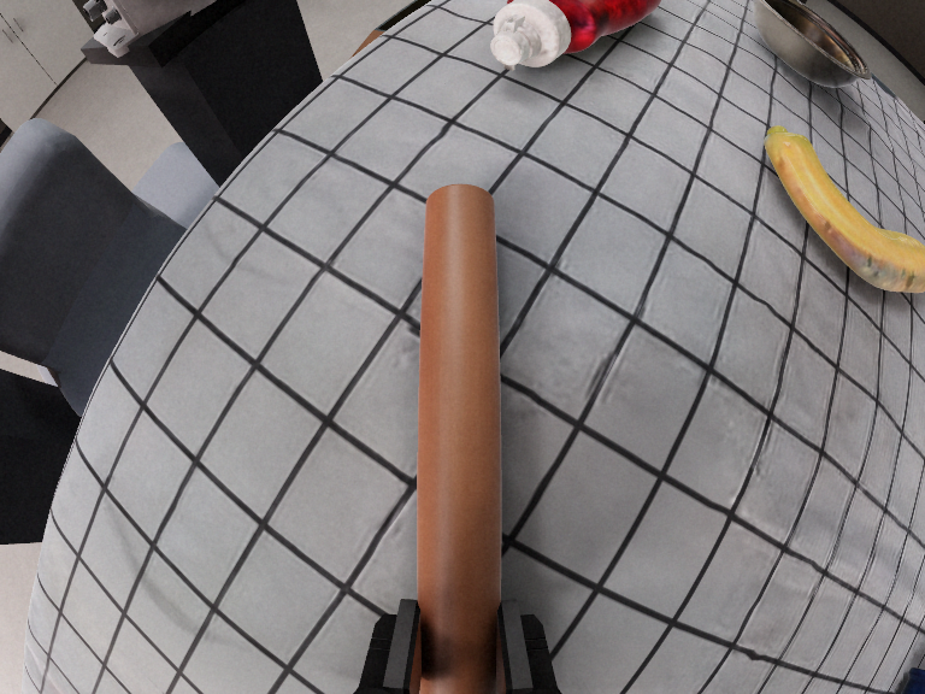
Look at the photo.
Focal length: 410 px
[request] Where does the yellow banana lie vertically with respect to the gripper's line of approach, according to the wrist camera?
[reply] About 13.5 centimetres up.
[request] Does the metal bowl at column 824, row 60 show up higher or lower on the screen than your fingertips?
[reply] The metal bowl at column 824, row 60 is higher in the 2D image.
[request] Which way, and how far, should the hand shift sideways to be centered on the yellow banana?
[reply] Looks like 26.1 centimetres to the right.
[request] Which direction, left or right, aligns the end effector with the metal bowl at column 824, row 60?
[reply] Right!
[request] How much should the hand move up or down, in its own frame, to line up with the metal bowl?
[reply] Target offset 29.9 centimetres up.
